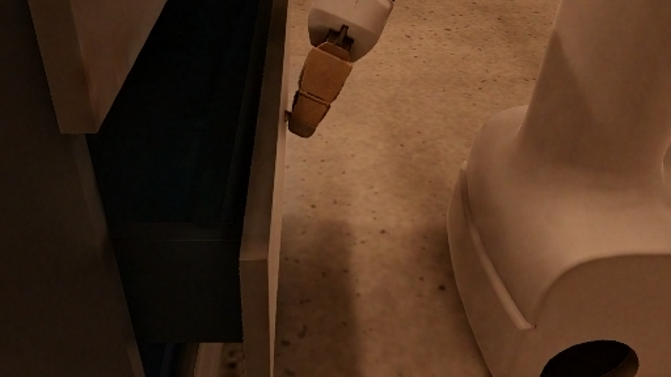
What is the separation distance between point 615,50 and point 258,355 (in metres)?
0.493

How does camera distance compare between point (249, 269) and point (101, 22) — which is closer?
point (101, 22)

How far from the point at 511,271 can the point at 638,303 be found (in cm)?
15.2

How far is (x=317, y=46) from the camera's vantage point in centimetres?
58.8

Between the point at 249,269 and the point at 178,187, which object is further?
the point at 178,187

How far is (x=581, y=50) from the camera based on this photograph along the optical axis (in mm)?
649

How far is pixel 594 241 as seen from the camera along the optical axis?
682mm

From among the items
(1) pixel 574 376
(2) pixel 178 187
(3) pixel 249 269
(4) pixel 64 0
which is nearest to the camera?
(4) pixel 64 0

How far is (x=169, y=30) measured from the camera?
82.9cm

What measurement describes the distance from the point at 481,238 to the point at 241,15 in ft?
1.544

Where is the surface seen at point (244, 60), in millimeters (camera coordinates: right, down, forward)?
(-130, -182, 828)

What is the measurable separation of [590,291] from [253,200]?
484 mm

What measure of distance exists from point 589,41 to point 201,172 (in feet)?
1.462

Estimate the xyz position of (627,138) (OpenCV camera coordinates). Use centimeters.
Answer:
(33.8, -5.8, 67.2)

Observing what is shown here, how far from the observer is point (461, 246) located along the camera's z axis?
914mm

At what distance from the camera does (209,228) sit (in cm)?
39.8

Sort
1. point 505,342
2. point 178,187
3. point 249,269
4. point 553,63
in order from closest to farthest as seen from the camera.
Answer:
point 249,269, point 178,187, point 553,63, point 505,342

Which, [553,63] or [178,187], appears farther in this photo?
[553,63]

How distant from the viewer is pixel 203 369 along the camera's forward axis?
2.015ft

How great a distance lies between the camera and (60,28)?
252 mm

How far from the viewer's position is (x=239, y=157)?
0.467 metres

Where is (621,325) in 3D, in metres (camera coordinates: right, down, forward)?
(0.361, 0.173, 0.731)

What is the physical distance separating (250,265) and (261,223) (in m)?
0.034
